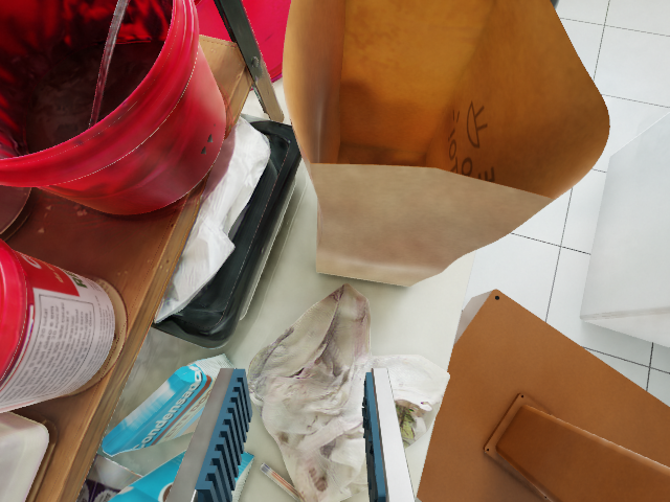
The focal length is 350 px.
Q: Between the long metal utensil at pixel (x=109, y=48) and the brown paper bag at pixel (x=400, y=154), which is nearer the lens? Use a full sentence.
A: Looking at the brown paper bag at pixel (x=400, y=154) and the long metal utensil at pixel (x=109, y=48), what sits nearer the lens is the long metal utensil.
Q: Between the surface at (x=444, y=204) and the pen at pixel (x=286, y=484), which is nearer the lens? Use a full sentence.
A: Looking at the pen at pixel (x=286, y=484) and the surface at (x=444, y=204), what sits nearer the lens is the surface at (x=444, y=204).
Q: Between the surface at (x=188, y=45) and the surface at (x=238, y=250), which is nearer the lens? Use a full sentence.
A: Looking at the surface at (x=238, y=250) and the surface at (x=188, y=45), what sits nearer the lens is the surface at (x=188, y=45).
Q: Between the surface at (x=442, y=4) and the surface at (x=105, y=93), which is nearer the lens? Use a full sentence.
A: Looking at the surface at (x=105, y=93) and the surface at (x=442, y=4), what sits nearer the lens is the surface at (x=442, y=4).
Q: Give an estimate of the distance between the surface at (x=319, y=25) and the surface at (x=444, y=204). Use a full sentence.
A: A straight line from the surface at (x=319, y=25) to the surface at (x=444, y=204) would be 16.1 cm long.
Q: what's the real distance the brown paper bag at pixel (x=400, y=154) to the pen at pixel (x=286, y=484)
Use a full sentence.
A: The distance separating the brown paper bag at pixel (x=400, y=154) and the pen at pixel (x=286, y=484) is roughly 41.7 cm.
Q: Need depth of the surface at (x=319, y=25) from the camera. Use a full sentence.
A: The surface at (x=319, y=25) is at a depth of 25.0 cm.
